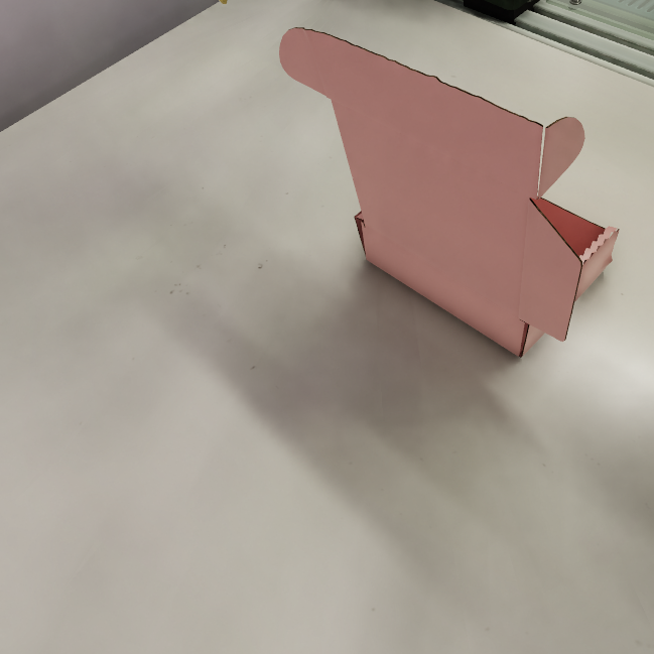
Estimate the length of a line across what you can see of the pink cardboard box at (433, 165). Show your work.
Physical size ≈ 23.7 cm
Opposite edges: (283, 69), (601, 272)
Apparent size = sqrt((601 - 283)^2 + (272 - 69)^2) = 377 px
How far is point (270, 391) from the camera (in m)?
0.399
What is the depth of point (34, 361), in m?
0.441
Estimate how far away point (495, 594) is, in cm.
31.4
